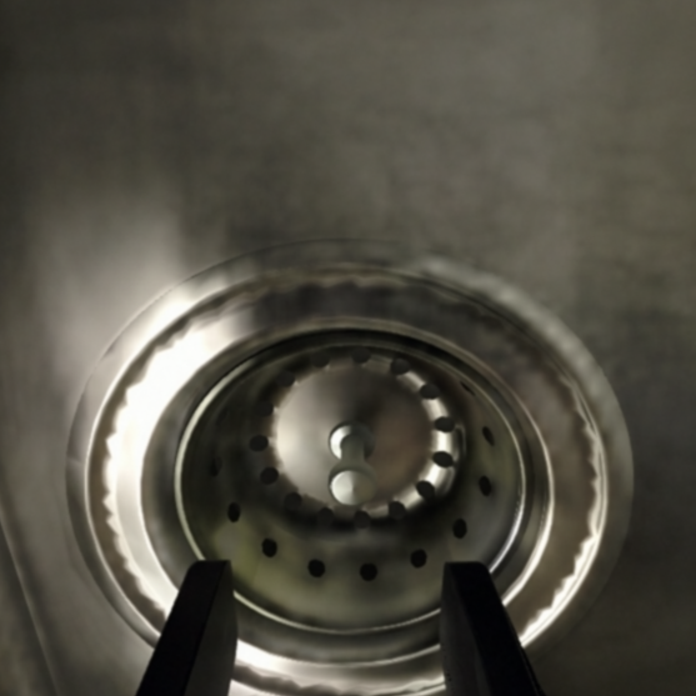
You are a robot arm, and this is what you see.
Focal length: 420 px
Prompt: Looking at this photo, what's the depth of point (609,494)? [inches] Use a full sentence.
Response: Point (609,494) appears at a camera distance of 3.6 in.

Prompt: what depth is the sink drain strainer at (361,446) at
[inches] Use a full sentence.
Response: In camera coordinates, the sink drain strainer at (361,446) has a depth of 4.7 in.

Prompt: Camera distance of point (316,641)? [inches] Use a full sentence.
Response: In this image, the depth of point (316,641) is roughly 4.5 in.

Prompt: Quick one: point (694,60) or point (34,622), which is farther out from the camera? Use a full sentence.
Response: For point (34,622) versus point (694,60), the deeper object is point (34,622).

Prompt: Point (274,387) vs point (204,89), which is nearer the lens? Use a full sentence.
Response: Comparing point (274,387) and point (204,89), the smaller distance from the camera belongs to point (204,89).

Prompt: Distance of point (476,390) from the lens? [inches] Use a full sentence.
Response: The range from the camera to point (476,390) is 3.6 in.

